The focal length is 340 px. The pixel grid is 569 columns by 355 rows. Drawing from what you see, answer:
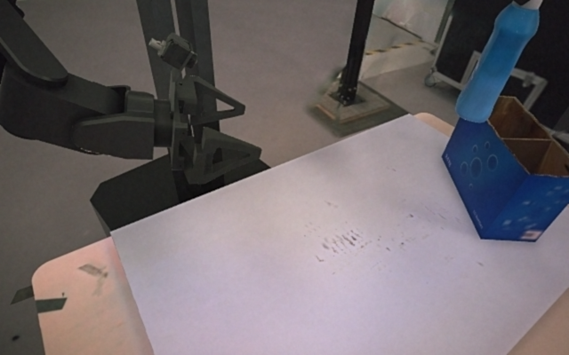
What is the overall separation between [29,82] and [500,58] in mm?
576

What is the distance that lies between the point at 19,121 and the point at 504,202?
67.2 cm

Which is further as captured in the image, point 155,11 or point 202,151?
point 155,11

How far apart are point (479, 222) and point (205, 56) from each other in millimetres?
733

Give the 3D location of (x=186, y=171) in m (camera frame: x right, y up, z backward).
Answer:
(-0.112, 0.007, -0.389)

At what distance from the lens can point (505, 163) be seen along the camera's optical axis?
22.25 inches

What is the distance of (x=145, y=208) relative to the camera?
3.847ft

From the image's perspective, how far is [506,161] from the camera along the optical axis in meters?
0.56

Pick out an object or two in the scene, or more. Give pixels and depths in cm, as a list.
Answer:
- open blue cardboard box [484, 166]: 62.3 cm
- blue plastic bottle [524, 26]: 45.3 cm

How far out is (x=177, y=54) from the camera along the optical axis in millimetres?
346

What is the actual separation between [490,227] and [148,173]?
113.2cm

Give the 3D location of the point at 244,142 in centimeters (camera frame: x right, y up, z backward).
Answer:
(-4.7, 4.1, -39.2)

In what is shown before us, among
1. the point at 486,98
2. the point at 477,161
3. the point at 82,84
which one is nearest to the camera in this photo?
the point at 82,84

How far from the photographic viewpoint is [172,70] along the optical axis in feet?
1.23

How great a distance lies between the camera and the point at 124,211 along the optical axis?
1.16 m

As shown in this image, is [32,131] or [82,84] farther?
[82,84]

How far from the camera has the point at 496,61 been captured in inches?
19.22

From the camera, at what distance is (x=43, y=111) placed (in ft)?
1.09
